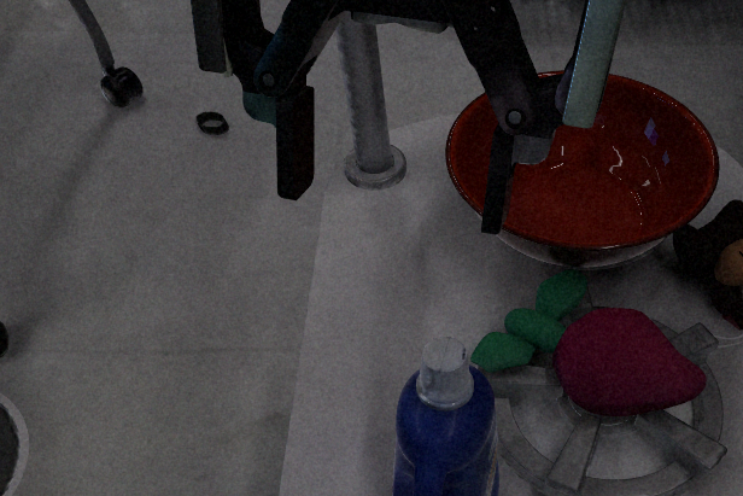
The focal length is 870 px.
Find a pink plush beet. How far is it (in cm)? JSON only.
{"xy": [600, 345], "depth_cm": 44.2}
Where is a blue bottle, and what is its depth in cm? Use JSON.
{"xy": [442, 471], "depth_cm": 37.3}
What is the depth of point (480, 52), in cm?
26.5
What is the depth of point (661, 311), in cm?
53.4
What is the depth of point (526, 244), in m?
0.482
